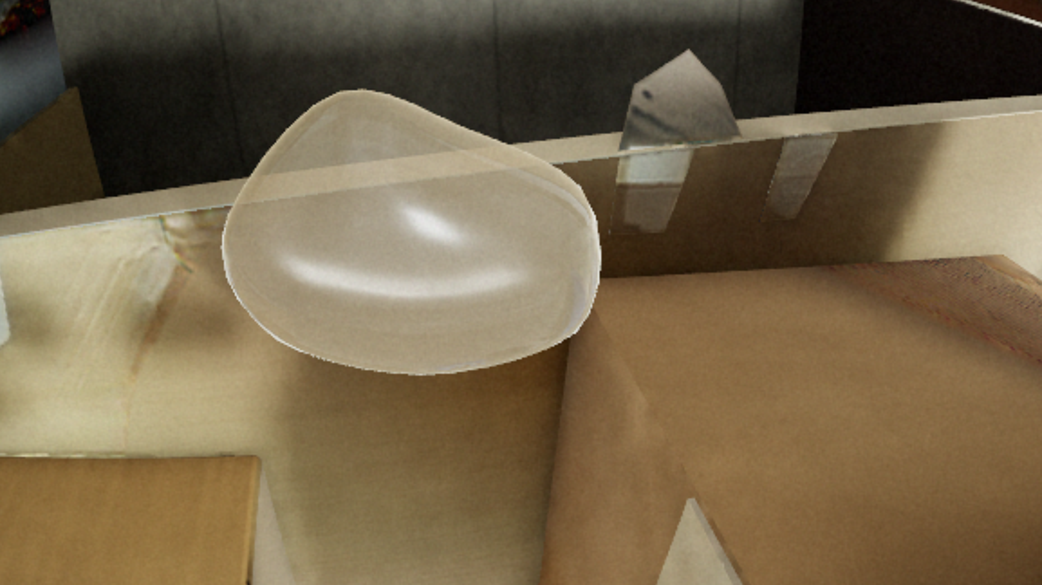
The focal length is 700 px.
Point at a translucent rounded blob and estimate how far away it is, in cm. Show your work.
Position in the image: (465, 213)
Endpoints: (363, 367), (466, 128)
Span in pixels = √((466 − 363)² + (367 − 128)²) = 260 px
Real span ≈ 8.5 cm
Distance = focal length × real span ÷ span in pixels = 700 × 8.5 ÷ 260 = 22.9 cm
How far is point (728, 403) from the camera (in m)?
0.222
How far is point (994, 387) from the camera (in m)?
0.231
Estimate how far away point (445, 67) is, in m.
1.074
